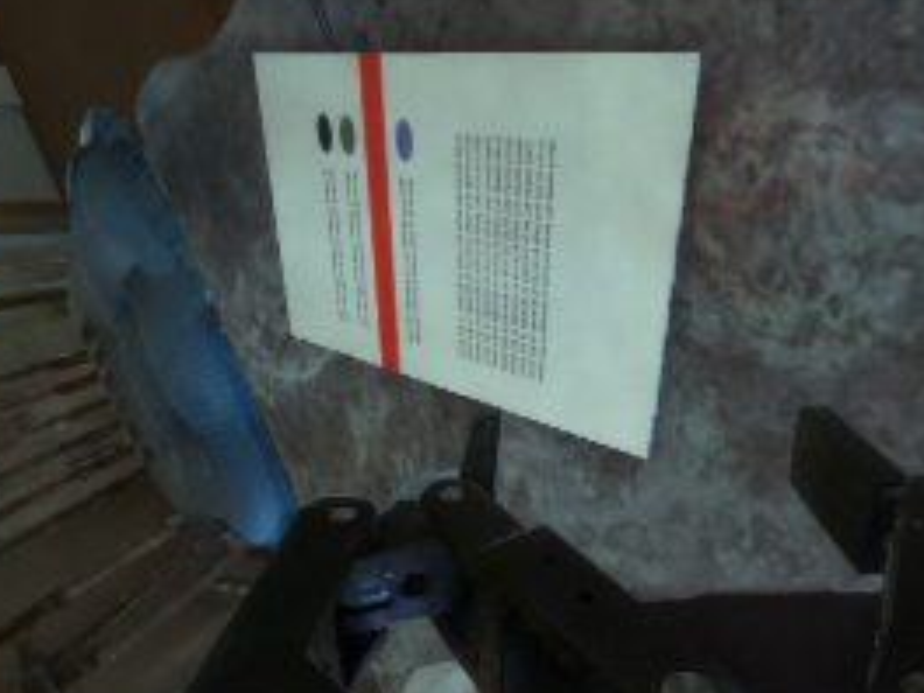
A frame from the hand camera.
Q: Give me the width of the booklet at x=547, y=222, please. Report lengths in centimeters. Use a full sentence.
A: Measured across, the booklet at x=547, y=222 comes to 15cm.
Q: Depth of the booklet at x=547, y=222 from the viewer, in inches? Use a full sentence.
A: The booklet at x=547, y=222 is at a depth of 10in.
